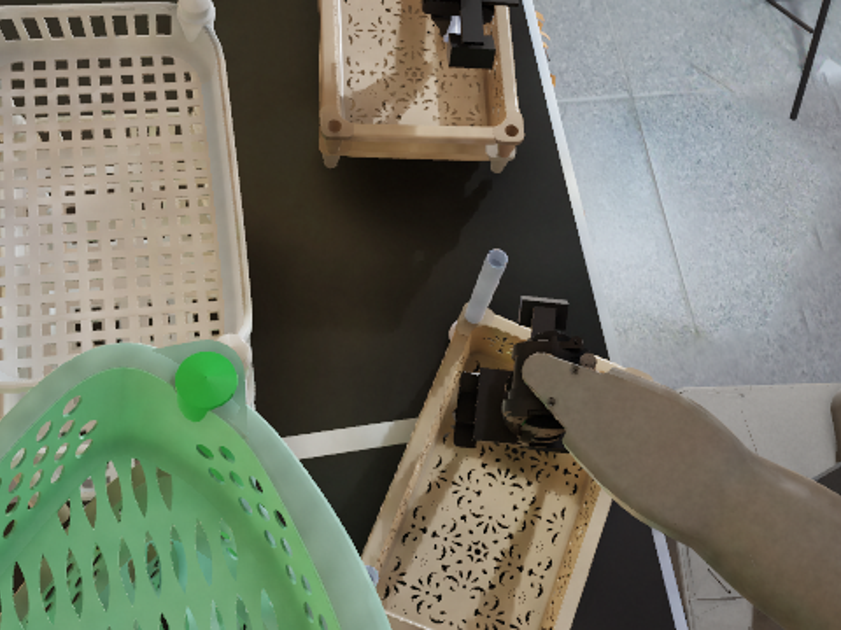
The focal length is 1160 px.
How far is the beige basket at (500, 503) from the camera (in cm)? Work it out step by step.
Real span ~ 19.6 cm
Edges: (403, 453), (600, 534)
Span in pixels = sqrt((600 - 403)**2 + (534 - 453)**2) = 213 px
Distance from the camera = focal length * real span / span in pixels = 1160 * 19.6 / 213 = 106.7 cm
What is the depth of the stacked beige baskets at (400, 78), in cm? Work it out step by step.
Real span ~ 19.4 cm
Edges: (321, 78), (514, 78)
Span in pixels = 514 - 321 = 193 px
Distance from the camera = focal length * real span / span in pixels = 1160 * 19.4 / 193 = 116.6 cm
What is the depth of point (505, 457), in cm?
112.6
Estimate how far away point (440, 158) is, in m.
1.19
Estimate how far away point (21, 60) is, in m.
0.83
